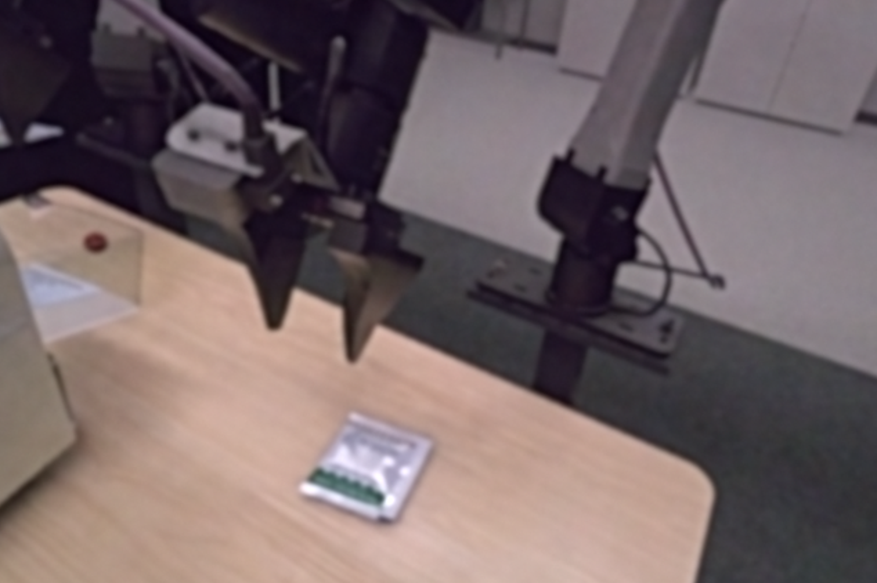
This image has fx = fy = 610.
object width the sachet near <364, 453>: 6.5cm
